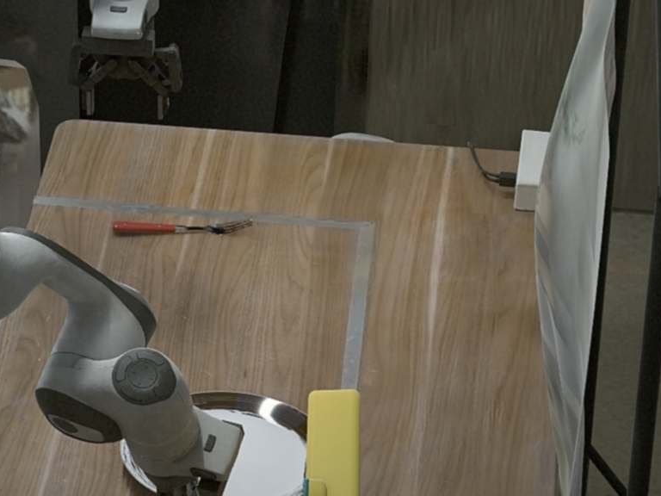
What is the distance between the camera and the red-handled fork @ [149, 227]? Use m. Digits only.

4.49

Depth to the point at [373, 332], please. Use m. Digits only.

4.32

What's the camera's distance to the point at [219, 463]? Use m. Digits only.

3.77

Say the depth of the point at [161, 132]. Use m. Digits only.

4.71

